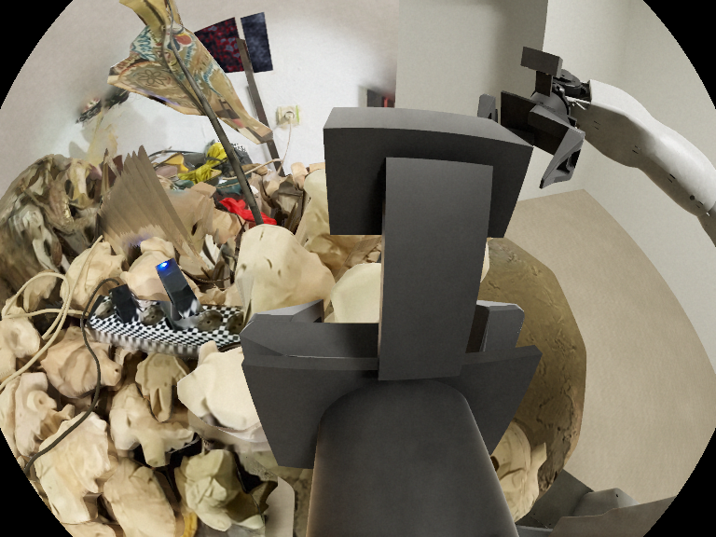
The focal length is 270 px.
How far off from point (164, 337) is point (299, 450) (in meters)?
0.29

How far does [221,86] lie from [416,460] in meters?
0.37

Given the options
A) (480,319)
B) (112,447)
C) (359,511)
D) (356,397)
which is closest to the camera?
(359,511)

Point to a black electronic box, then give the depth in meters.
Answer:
(172, 270), 0.267 meters

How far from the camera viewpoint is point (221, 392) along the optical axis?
0.17 m

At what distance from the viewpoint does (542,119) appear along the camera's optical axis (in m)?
0.22

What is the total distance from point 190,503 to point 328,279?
32.9 cm

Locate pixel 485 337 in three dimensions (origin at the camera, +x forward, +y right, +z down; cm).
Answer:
(10.6, 5.6, 3.0)

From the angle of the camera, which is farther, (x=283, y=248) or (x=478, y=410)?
(x=283, y=248)

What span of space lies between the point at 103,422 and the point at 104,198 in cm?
45.9

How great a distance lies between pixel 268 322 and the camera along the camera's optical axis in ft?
0.33

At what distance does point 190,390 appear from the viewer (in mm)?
175

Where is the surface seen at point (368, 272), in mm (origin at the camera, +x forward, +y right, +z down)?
(153, 6, 2)

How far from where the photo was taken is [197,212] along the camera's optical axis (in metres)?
0.50

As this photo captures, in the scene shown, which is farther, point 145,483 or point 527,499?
point 145,483

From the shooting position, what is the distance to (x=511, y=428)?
181mm

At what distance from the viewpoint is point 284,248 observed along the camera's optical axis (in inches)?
10.84

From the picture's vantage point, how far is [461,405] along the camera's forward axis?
7.3cm

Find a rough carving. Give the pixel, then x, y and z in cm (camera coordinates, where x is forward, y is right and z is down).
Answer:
(153, 371), at (25.6, -25.9, 13.0)
